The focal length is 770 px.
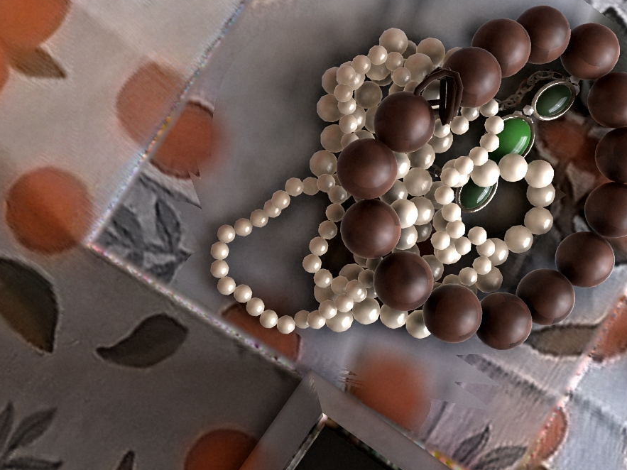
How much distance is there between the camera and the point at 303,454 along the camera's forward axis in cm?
14.4

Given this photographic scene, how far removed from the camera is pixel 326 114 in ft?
0.651

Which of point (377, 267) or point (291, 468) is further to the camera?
point (377, 267)

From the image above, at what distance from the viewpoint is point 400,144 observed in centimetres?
17.7

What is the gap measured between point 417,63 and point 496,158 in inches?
1.32

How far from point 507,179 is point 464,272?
0.026m

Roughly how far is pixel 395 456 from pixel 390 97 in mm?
79

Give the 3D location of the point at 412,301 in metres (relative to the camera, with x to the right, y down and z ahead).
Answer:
(0.023, 0.016, 0.182)

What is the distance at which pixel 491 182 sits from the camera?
0.195 metres

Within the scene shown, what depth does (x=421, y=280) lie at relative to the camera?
18.1cm

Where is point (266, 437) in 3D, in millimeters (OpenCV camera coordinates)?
(-12, 50, 192)

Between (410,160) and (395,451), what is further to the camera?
(410,160)

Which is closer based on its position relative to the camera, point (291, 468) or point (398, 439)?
point (291, 468)

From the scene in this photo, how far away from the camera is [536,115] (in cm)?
20.2

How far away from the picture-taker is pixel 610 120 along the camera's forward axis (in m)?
0.196

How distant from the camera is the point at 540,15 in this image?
188mm

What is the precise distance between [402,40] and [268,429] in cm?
10.4

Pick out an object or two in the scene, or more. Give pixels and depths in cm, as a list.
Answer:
- white pearl necklace [257,217]: 19.9 cm
- green pendant necklace [555,92]: 20.1 cm
- brown wooden bead bracelet [488,64]: 17.8 cm
